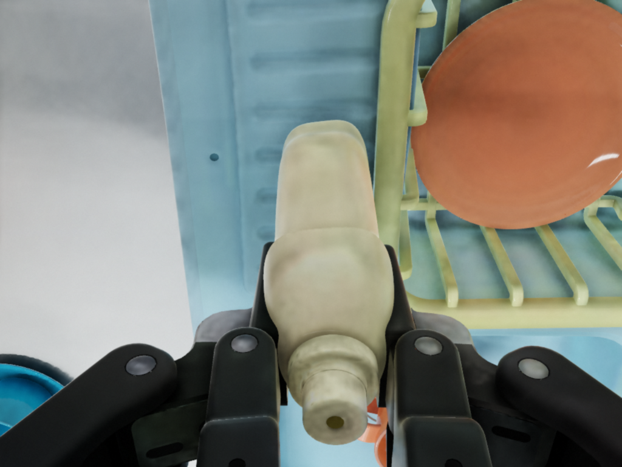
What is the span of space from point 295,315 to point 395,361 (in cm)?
2.1

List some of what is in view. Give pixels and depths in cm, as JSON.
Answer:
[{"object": "cream toy", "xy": [348, 313], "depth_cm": 10.9}, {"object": "yellow green basket", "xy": [596, 312], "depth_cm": 22.0}, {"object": "blue plate", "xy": [27, 374], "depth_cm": 37.7}]

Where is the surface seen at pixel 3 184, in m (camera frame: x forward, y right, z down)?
(0.312, -0.169, -0.027)

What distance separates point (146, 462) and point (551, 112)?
206 mm

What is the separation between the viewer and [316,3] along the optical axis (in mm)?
167

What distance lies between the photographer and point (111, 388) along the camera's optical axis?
0.096 meters

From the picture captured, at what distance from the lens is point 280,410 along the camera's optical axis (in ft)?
1.113

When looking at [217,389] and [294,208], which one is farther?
[294,208]

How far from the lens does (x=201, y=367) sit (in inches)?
4.26

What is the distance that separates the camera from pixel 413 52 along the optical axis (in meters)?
0.172

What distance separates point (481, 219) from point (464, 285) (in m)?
0.037

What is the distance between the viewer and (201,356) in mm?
111

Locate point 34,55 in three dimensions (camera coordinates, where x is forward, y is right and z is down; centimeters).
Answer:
(27.6, -13.5, -8.7)

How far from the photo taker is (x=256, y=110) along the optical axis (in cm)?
18.3

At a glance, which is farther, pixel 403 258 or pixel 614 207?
pixel 614 207

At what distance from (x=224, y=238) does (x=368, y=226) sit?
0.096 m

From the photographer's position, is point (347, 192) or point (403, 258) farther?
point (403, 258)

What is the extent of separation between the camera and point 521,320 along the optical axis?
221mm
